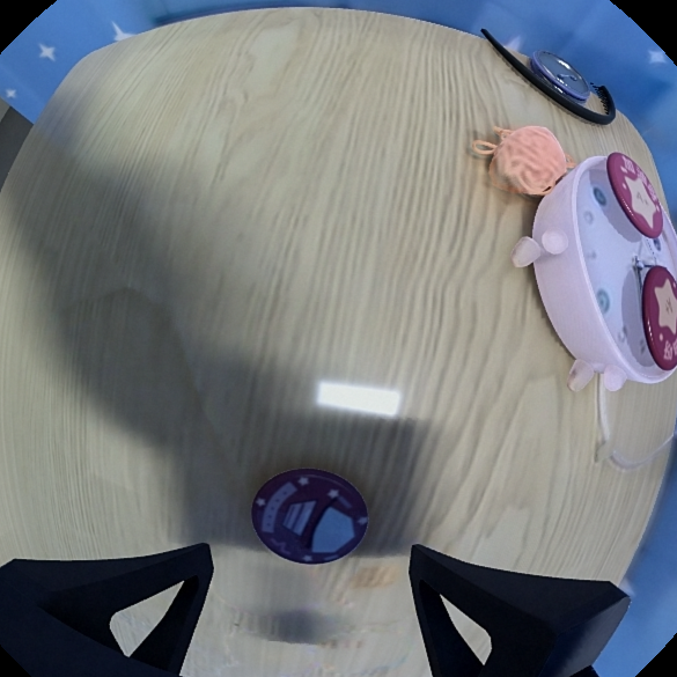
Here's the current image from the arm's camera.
> The black plastic headband near 538,82 — depth?
Looks like 0.137 meters.
> What's the camera's distance to the peach hair tie near 536,146?
Somewhere near 0.107 meters.
> what's the real distance the black plastic headband near 538,82 to the magenta star brooch near 640,193
The distance is about 0.125 meters.
> Quick one: the surface at 109,560 or the magenta star brooch near 640,193, which is farther out from the camera?
I'd go with the magenta star brooch near 640,193.
> Tell me if the surface at 462,564 is farther away than the surface at 324,528.
No.
> depth of the surface at 603,204
Approximately 0.106 meters.
